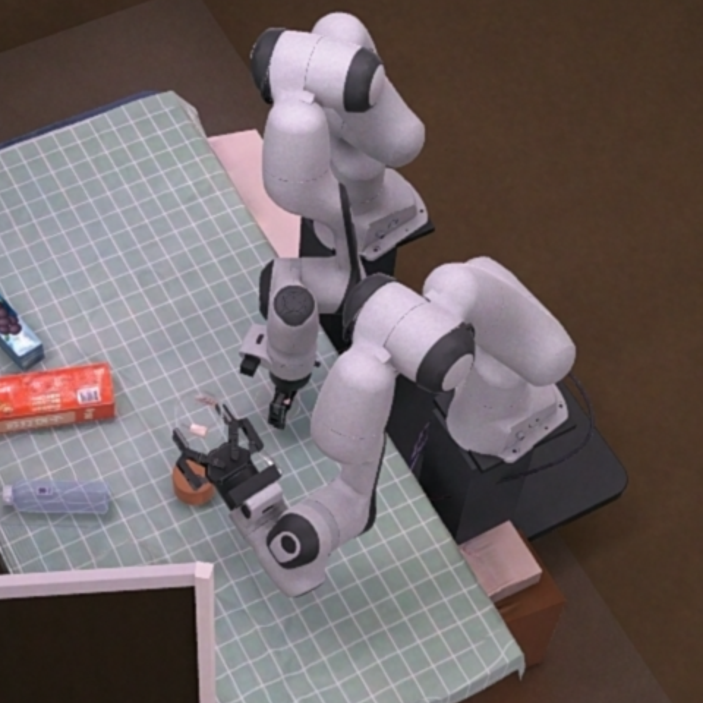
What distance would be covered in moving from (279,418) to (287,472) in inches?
4.18

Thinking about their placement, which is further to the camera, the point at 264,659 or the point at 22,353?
the point at 22,353

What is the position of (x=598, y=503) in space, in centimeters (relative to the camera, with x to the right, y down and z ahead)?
(52.9, 32.5, 366.9)

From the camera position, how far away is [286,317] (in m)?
2.815

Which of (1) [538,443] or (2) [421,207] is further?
(2) [421,207]

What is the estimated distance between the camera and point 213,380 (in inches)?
123.56

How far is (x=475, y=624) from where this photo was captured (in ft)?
9.550

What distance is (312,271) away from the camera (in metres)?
2.896

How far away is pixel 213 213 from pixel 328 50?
724mm

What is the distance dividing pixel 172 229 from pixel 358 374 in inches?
36.67

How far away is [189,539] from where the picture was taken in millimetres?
2964

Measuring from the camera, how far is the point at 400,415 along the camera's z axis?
3.756 metres

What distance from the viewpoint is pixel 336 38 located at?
276.2cm

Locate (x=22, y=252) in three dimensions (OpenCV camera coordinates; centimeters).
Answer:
(-62.6, -18.8, 326.4)

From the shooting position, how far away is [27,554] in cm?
293.1

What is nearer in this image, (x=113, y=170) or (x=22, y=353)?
(x=22, y=353)

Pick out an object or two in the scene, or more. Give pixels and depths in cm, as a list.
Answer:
- blue box (5, 321): 312.5 cm
- translucent blue bottle (34, 501): 293.3 cm
- orange box (66, 393): 303.7 cm

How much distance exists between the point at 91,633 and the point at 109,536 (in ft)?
3.434
